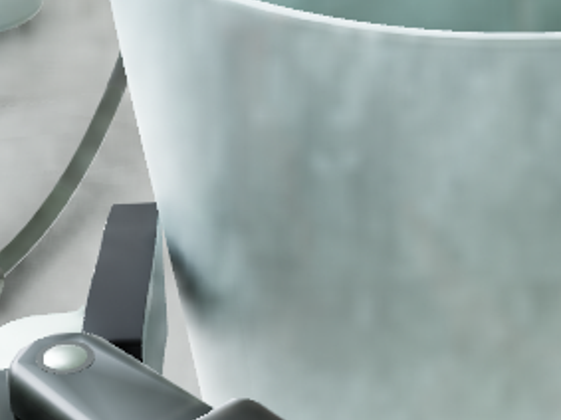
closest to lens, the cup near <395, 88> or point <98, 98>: cup near <395, 88>
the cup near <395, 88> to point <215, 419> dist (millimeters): 35
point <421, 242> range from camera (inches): 5
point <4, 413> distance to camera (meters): 0.12
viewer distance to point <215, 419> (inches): 4
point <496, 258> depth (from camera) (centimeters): 12
